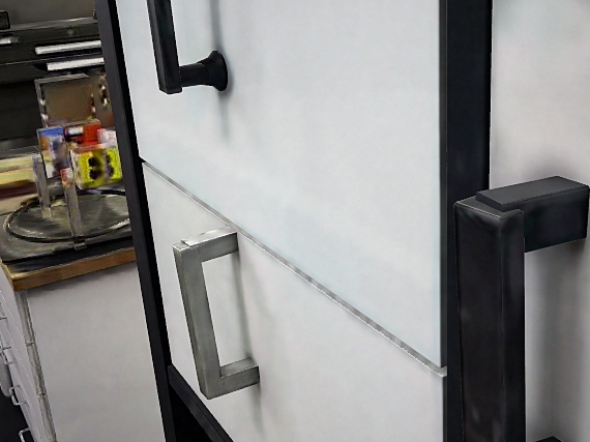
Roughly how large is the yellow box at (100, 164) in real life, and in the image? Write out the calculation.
Real size ≈ 13.2 cm
Edge pixels: (73, 170), (117, 162)
Apparent size = √((117 - 73)² + (170 - 162)²) = 45 px
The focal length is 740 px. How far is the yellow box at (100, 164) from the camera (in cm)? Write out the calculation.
Depth = focal length × real size / apparent size = 740 × 13.2 / 45 = 217.1 cm
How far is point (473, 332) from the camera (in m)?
0.18
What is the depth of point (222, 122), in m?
0.37
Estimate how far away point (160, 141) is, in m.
0.47
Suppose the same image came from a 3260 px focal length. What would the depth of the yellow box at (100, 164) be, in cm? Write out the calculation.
Depth = focal length × real size / apparent size = 3260 × 13.2 / 45 = 956.3 cm
